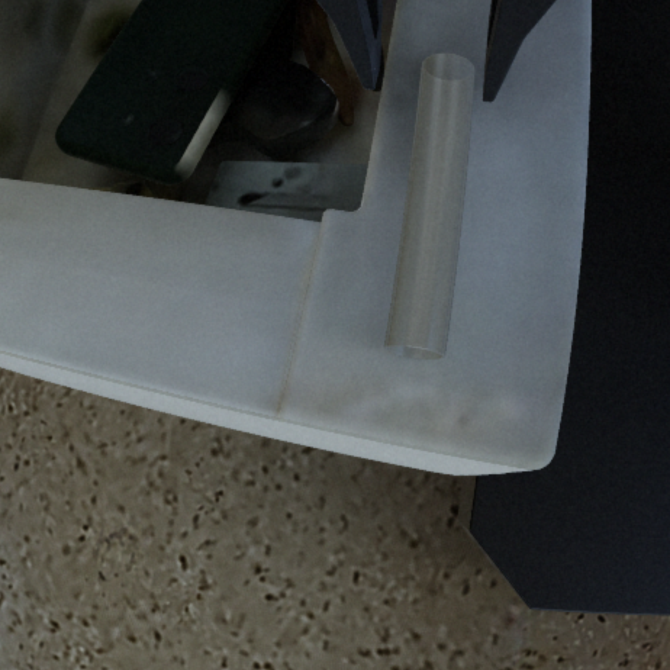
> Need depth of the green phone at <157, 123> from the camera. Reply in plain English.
About 34.4cm from the camera.
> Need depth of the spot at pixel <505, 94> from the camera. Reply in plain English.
About 21.6cm from the camera.
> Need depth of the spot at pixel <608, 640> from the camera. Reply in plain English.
About 77.5cm from the camera.
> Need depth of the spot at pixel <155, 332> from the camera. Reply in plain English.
About 21.8cm from the camera.
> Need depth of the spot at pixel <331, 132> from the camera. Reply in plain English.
About 38.1cm from the camera.
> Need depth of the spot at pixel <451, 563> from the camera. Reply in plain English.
About 81.8cm from the camera.
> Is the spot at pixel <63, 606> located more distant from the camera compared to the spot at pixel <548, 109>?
Yes.
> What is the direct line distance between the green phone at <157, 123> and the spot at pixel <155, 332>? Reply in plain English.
Around 16.7cm, point to point.
